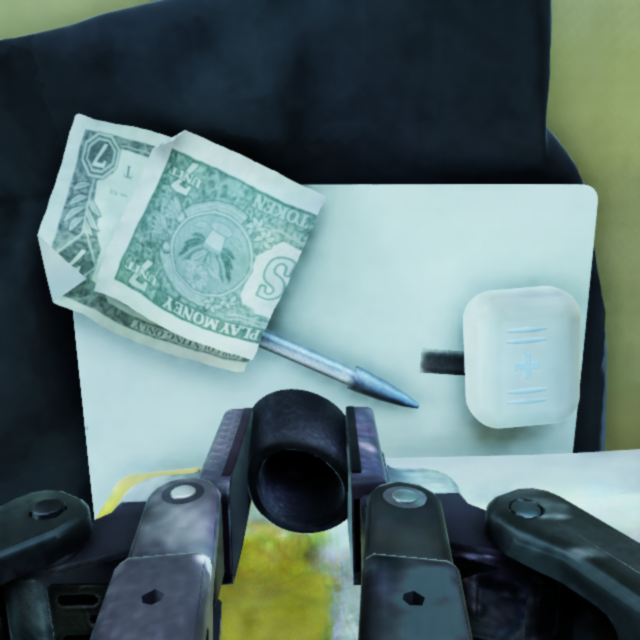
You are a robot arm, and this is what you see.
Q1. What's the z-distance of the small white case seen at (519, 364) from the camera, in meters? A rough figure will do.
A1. I'd estimate 0.21 m.

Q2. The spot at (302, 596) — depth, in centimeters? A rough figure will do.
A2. Roughly 19 cm.

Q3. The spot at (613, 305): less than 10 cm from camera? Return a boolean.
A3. false

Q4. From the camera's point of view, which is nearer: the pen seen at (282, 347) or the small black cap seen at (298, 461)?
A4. the small black cap

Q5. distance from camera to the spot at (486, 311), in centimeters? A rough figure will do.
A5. About 21 cm.

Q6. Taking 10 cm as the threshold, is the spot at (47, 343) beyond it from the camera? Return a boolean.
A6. true

